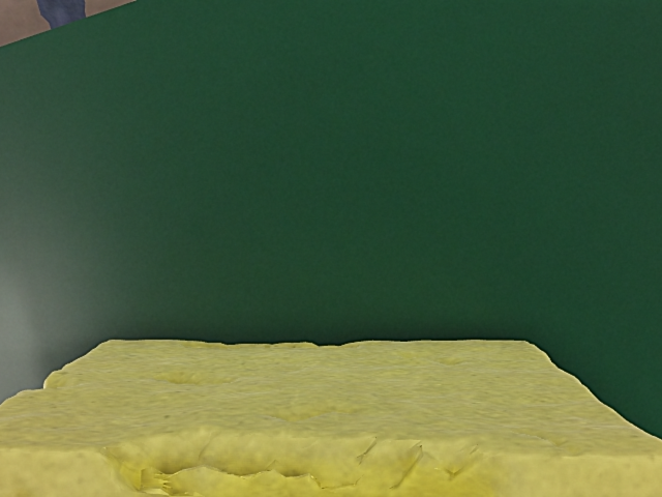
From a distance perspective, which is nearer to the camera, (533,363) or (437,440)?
(437,440)

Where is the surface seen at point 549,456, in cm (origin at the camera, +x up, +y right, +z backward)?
(-1.7, 1.8, -7.2)

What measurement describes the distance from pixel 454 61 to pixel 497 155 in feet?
0.049

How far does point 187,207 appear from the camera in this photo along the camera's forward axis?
0.427 feet

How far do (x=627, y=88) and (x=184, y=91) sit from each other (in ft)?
0.210

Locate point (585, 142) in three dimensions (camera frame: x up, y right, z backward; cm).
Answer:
(1.5, 3.7, -13.0)

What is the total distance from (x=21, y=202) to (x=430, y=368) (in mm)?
64

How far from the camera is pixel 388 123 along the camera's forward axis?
12.9cm

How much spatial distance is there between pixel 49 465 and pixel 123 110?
68 millimetres

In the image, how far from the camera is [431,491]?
0.076 m

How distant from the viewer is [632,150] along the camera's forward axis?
130mm

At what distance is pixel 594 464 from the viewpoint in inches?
2.83

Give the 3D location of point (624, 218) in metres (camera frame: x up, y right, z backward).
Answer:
(0.004, 0.043, -0.131)

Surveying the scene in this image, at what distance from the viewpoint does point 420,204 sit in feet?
0.428

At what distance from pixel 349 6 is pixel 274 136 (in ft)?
0.070

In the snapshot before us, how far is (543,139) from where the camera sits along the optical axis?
0.426ft

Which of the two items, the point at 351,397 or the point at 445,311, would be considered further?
the point at 445,311

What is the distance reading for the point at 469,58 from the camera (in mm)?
129

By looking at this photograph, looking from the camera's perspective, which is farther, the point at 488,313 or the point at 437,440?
the point at 488,313

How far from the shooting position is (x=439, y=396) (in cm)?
9.4
